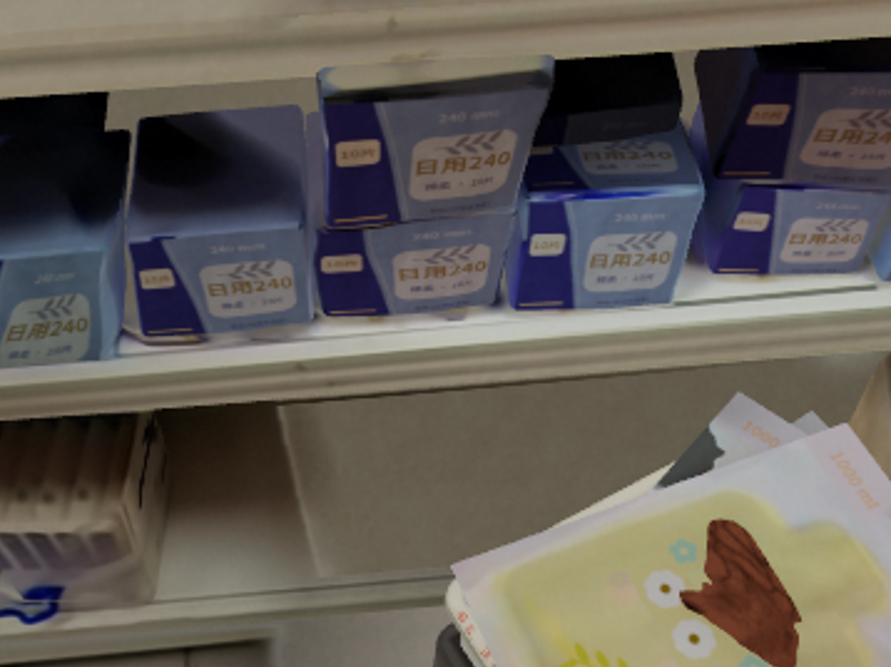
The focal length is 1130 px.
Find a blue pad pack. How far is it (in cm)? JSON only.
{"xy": [202, 250], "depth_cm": 74.6}
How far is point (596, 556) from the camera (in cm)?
81.1
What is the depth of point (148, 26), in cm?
62.7
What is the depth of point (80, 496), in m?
1.043
